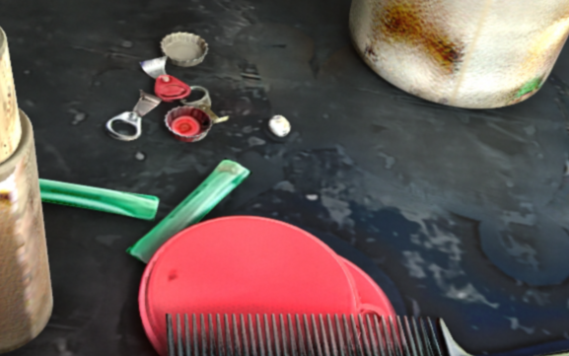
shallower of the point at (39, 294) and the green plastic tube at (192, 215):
point at (39, 294)
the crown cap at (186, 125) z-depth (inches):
18.8
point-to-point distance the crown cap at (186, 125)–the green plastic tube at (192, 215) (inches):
2.8
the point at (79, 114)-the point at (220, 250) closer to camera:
point at (220, 250)
